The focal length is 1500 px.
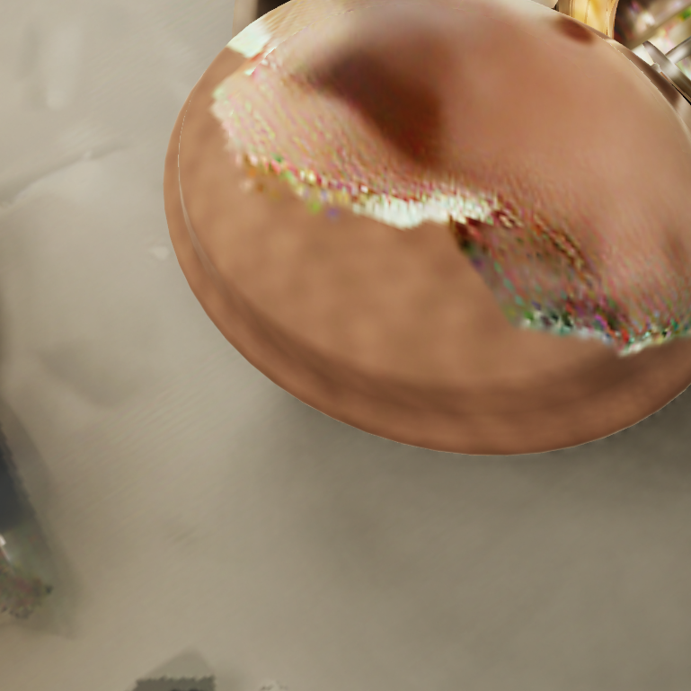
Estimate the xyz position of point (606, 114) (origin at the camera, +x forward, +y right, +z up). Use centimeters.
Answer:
(31.3, 5.4, 4.8)

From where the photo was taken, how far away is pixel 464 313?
0.29 meters

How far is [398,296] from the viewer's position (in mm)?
298

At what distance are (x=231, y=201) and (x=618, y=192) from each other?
7.9cm

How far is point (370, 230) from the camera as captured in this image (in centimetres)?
30.4

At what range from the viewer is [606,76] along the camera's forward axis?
0.32 m

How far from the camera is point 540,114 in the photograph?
1.028ft

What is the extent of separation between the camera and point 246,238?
308 mm

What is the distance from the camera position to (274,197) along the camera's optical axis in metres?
0.31

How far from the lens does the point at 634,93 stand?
317 millimetres

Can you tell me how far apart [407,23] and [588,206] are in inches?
2.36

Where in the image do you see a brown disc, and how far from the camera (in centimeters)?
(466,211), 30.4 centimeters

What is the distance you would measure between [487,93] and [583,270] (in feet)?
0.15

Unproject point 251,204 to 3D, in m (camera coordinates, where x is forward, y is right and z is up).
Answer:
(0.310, -0.019, 0.029)

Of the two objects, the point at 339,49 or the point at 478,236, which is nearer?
the point at 478,236

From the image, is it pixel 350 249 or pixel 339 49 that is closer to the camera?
pixel 350 249

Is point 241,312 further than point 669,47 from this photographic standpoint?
No

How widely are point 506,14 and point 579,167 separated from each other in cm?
4.3
